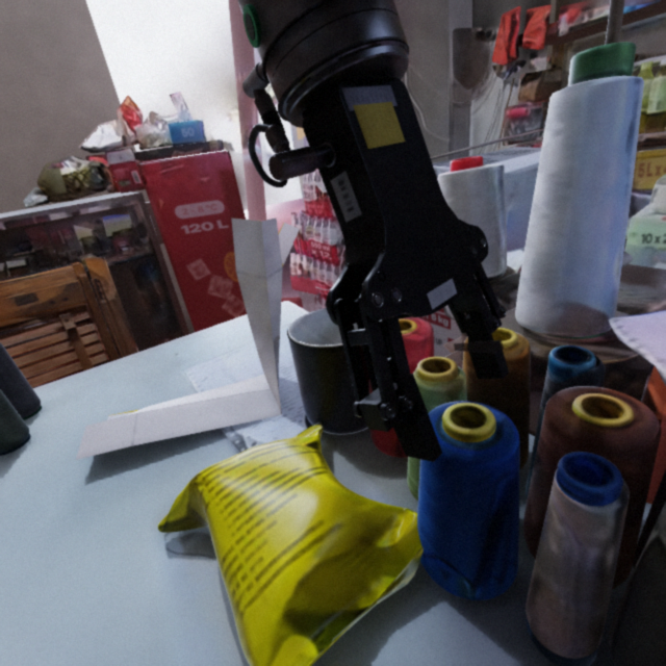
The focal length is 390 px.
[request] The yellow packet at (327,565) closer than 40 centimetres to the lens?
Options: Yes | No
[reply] Yes
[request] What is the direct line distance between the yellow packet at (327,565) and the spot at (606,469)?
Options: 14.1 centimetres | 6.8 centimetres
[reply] 14.1 centimetres
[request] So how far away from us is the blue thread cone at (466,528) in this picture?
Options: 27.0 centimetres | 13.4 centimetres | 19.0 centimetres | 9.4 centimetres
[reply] 19.0 centimetres
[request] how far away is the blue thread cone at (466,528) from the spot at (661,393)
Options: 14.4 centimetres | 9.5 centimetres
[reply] 14.4 centimetres
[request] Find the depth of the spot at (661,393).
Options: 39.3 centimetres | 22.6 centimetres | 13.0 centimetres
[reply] 22.6 centimetres
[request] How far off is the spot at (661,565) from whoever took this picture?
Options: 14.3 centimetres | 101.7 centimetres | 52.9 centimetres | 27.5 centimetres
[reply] 14.3 centimetres
